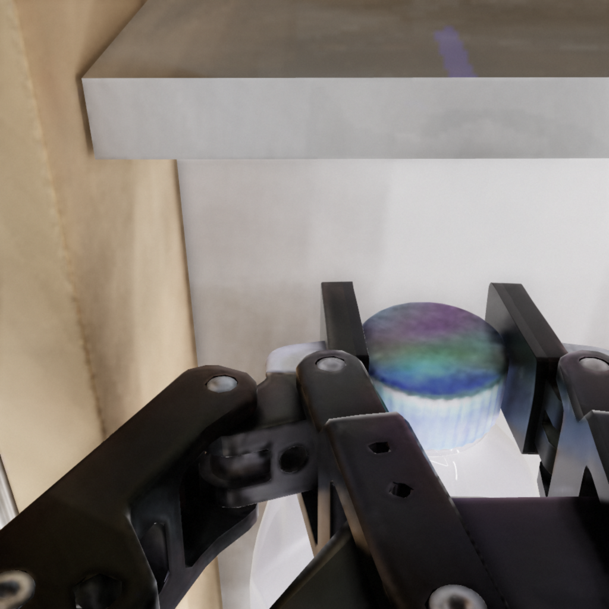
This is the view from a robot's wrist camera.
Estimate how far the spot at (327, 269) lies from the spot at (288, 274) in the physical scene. 11 mm
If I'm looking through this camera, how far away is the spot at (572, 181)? 183 mm
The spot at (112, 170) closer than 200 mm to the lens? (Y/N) Y
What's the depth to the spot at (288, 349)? 141 mm
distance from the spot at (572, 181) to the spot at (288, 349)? 91 mm
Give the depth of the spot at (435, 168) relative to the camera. 181 mm
